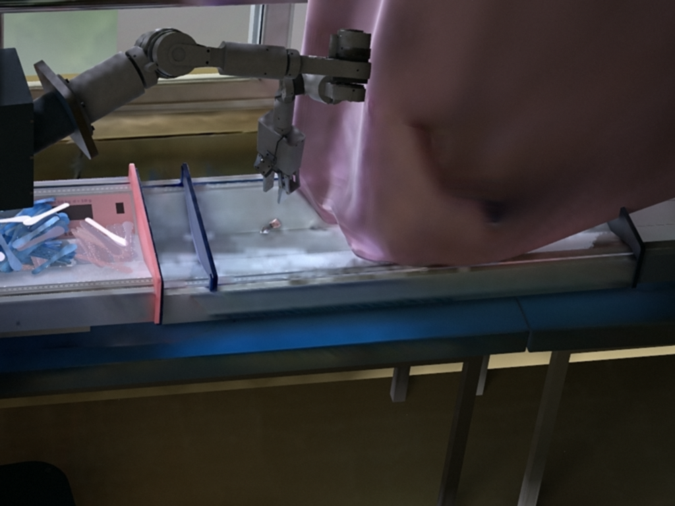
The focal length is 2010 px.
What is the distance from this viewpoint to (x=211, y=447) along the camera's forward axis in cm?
466.5

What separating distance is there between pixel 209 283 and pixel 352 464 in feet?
2.758

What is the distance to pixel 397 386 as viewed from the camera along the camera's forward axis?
481.0cm

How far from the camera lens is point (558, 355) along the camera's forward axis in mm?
4250

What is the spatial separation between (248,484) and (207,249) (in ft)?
2.485

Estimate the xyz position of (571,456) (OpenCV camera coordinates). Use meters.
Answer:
(0.552, 0.482, 4.756)

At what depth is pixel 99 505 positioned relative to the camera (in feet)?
14.735

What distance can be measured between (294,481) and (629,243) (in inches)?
37.89

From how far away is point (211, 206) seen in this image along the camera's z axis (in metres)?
4.254

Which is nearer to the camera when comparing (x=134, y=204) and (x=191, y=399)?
(x=134, y=204)

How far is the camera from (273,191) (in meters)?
4.297

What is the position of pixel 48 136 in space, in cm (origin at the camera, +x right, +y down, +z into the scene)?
(-47.9, -19.3, 334.2)

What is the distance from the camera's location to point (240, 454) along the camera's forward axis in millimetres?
4656

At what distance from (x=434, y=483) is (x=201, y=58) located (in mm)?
1600

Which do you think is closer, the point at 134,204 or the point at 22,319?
the point at 22,319

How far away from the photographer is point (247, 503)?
4538mm

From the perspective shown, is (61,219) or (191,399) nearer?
(61,219)
